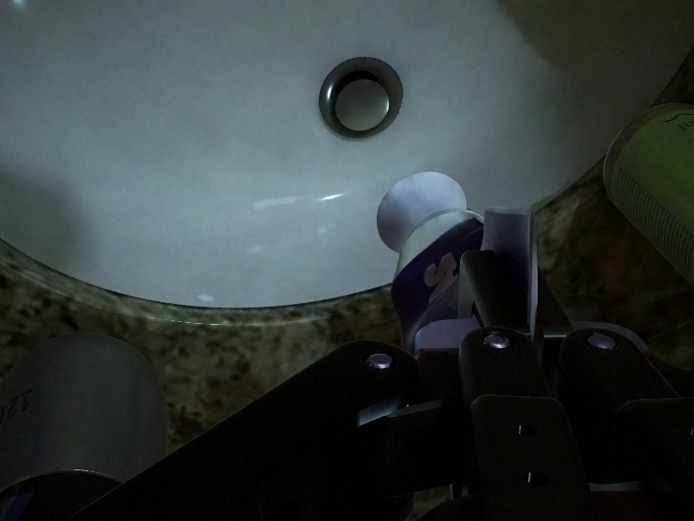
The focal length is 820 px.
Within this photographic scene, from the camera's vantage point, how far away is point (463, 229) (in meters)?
0.24

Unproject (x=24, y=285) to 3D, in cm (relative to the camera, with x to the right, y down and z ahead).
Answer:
(-16.4, 1.3, 41.7)

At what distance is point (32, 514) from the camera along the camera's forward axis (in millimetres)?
407

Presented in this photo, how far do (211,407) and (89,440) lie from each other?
130 millimetres

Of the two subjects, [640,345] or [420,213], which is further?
[420,213]

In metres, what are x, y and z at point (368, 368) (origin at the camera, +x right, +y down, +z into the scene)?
(0.003, 0.016, 0.119)

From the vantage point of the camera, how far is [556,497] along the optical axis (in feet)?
0.28

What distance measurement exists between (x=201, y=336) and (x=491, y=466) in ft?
1.23

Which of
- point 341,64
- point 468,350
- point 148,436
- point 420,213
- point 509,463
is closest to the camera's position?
point 509,463

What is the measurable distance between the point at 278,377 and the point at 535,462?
0.40 metres

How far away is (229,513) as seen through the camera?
0.09 metres

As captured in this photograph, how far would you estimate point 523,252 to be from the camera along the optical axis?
0.15 meters

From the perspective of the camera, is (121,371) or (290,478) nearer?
(290,478)

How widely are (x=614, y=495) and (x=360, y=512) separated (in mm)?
42

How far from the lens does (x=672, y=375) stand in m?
0.13

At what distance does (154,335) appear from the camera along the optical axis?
0.45 metres

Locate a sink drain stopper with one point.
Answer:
[361, 103]

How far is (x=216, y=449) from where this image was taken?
0.10 metres
